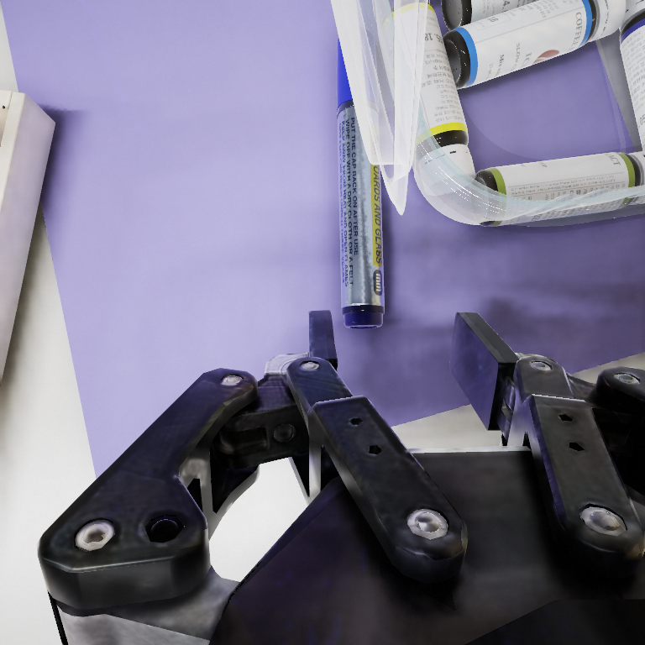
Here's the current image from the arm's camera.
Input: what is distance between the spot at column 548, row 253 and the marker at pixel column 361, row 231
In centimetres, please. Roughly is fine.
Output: 9 centimetres
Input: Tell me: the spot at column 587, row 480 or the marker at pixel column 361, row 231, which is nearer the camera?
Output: The spot at column 587, row 480
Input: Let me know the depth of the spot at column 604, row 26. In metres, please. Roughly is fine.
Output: 0.22 metres
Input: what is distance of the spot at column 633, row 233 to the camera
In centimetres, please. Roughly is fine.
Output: 23 centimetres
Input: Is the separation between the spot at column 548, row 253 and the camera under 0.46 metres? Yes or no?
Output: Yes
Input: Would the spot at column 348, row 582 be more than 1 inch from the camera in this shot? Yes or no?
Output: Yes
